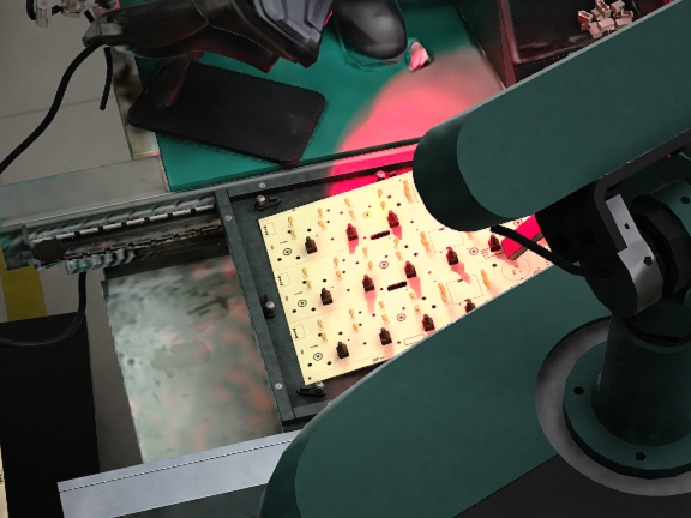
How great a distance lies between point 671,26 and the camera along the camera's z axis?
0.732 m

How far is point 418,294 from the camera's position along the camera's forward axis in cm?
154.8

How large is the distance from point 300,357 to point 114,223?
21.2cm

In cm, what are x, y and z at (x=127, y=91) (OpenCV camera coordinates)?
(-18.3, -14.1, 169.9)

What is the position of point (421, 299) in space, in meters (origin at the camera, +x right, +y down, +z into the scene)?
(0.058, 0.031, 1.544)

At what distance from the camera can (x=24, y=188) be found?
1.639 meters

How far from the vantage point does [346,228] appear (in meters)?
1.598

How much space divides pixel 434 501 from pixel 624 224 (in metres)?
0.147

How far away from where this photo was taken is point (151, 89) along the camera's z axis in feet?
5.445

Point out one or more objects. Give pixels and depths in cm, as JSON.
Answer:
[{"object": "scanner", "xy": [161, 30], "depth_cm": 159.7}]

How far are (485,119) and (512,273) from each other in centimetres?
84.6

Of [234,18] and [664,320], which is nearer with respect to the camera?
[664,320]

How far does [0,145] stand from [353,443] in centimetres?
192.8

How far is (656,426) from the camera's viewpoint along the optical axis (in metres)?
0.809

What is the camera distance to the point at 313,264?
1583mm

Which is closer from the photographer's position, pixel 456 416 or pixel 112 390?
pixel 456 416

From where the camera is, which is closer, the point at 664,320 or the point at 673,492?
the point at 664,320

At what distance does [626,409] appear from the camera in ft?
2.646
